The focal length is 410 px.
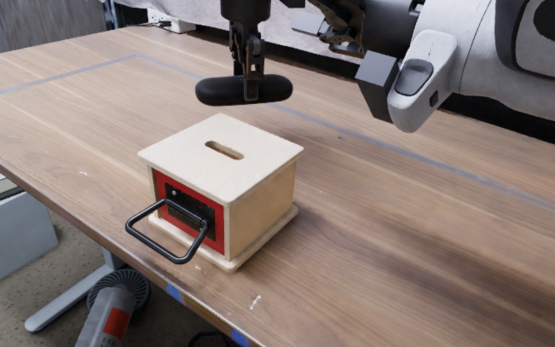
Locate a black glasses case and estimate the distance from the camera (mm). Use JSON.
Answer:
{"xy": [233, 90], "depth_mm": 656}

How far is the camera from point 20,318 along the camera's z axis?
140.5 cm

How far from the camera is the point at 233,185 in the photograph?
45.7 cm

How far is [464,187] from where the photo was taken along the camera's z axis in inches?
26.61

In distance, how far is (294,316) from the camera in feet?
1.477

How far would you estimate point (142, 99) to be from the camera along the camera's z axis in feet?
2.856

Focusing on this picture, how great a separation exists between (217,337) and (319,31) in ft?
3.923

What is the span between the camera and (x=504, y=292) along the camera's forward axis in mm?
495

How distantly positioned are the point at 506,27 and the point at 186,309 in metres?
1.425

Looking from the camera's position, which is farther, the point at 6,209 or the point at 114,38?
the point at 6,209

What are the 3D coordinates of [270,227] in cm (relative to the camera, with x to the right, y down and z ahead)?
(-0.9, 7.3, 55.3)

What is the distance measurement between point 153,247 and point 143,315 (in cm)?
110.7

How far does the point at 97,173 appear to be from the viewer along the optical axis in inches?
25.45

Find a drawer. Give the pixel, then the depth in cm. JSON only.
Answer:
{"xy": [190, 209], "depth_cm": 49.9}

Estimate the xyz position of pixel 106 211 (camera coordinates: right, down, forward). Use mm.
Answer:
(-236, 52, 576)

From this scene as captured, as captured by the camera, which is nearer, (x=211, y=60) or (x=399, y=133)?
(x=399, y=133)

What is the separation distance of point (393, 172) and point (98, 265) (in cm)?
132.7

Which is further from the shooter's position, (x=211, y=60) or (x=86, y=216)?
(x=211, y=60)

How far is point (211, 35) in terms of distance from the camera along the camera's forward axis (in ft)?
4.146

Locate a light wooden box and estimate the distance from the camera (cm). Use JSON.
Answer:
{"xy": [182, 157], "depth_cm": 49.7}
